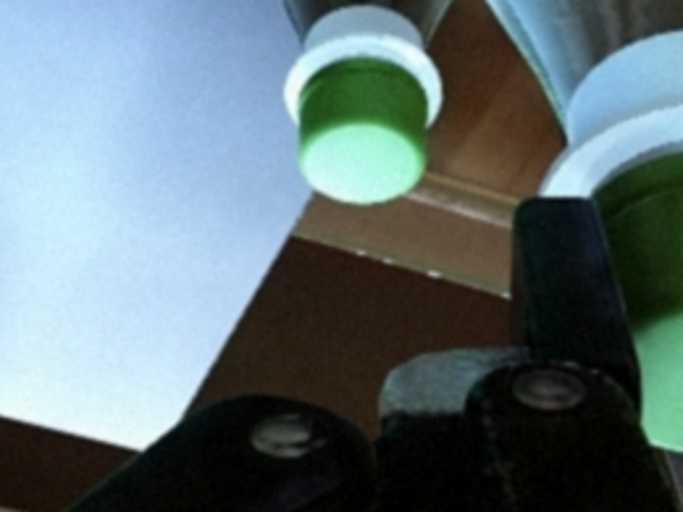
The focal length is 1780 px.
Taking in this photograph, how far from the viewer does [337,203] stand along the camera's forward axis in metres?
1.620

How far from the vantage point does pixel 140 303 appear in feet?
2.083

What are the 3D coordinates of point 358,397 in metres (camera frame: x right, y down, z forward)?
(0.014, 0.118, 1.502)

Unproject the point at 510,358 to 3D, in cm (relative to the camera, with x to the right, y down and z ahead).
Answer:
(1.3, 0.8, 14.2)

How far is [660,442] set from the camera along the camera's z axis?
168 mm

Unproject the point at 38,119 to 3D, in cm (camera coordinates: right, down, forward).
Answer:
(-9.7, -4.4, 56.7)

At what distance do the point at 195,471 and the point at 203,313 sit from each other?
1.719 feet

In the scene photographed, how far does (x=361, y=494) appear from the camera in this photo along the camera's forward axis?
0.118 meters

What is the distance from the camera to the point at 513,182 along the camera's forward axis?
167.1 cm

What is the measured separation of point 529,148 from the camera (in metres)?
1.635

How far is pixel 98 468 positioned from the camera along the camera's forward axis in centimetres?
135.9

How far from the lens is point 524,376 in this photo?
0.412ft

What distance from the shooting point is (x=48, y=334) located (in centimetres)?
65.0
